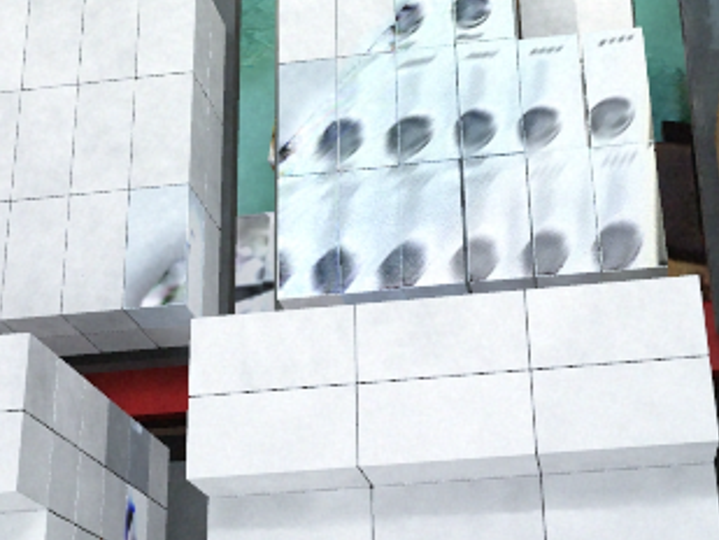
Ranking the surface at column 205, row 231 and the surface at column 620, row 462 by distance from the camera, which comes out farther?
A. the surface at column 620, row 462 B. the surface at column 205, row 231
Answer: B
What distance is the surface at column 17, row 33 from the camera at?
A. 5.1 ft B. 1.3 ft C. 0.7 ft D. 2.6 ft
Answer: A
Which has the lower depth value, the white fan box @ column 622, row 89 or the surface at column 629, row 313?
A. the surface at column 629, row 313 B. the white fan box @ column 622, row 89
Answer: A
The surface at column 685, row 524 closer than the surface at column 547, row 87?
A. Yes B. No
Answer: A
